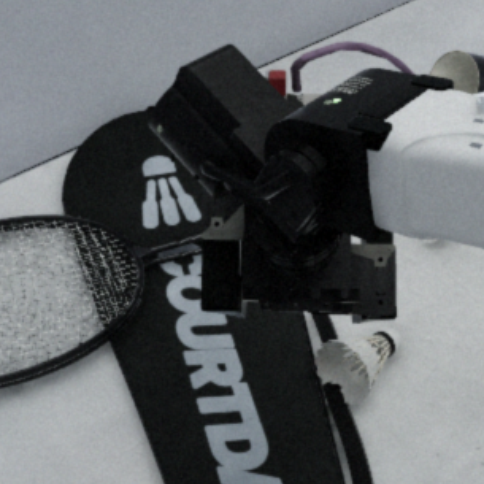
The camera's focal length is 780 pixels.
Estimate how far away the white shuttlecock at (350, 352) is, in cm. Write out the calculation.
True span ≈ 5.3 cm
Endpoints: (330, 339), (379, 371)
Span in pixels = √((379 − 330)² + (371 − 339)²) = 59 px
Distance = focal length × true span / span in pixels = 780 × 5.3 / 59 = 70.1 cm
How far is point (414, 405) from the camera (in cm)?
72.7
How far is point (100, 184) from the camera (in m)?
0.896
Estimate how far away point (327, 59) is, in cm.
115.8
